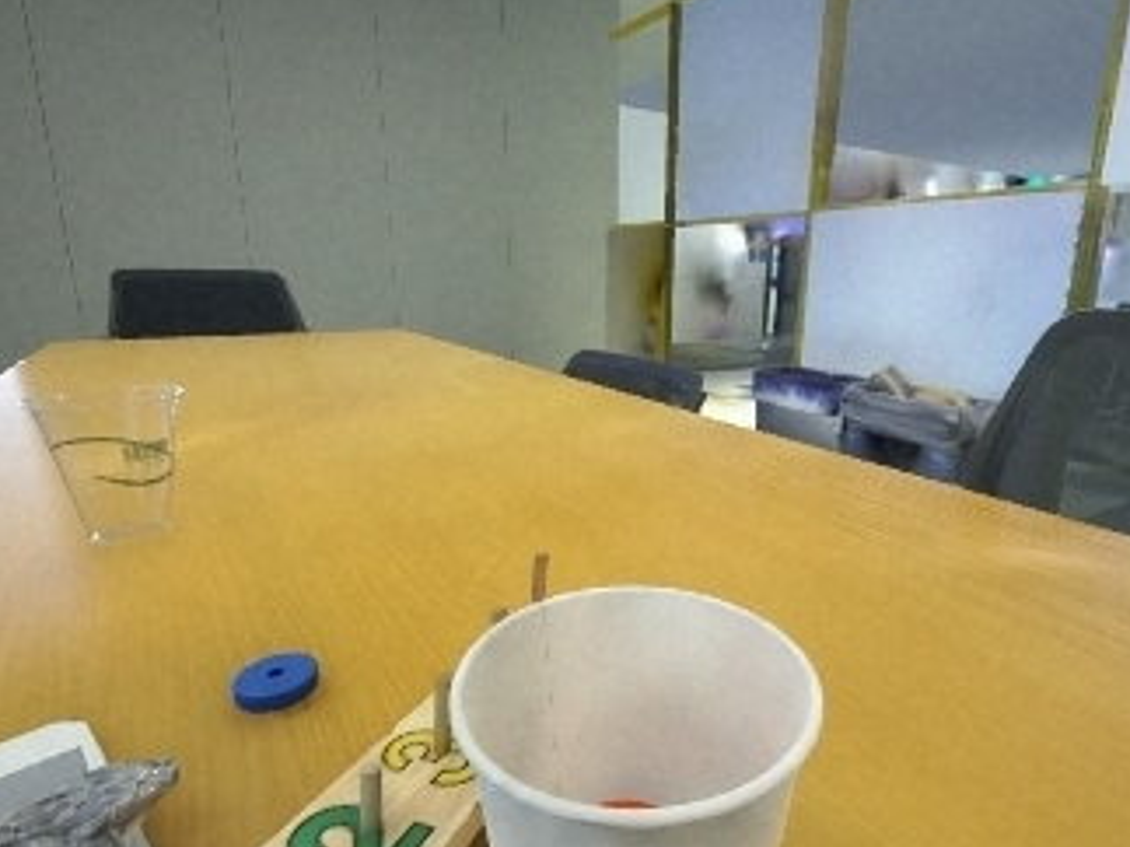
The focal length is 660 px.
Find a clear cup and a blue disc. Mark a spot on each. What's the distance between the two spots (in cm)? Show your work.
Clear cup: at (134, 421), depth ≈ 46.5 cm
Blue disc: at (292, 677), depth ≈ 31.7 cm
Difference in the image plane ≈ 22.8 cm
Depth difference = 46.5 - 31.7 = 14.8 cm
Straight-line distance = √(difference in the image plane² + depth difference²) = √(22.8² + 14.8²) = 27.2 cm
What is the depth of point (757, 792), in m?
0.124
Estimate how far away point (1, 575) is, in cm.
43.7
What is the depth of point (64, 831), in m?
0.218
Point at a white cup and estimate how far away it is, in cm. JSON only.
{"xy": [697, 719], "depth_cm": 20.1}
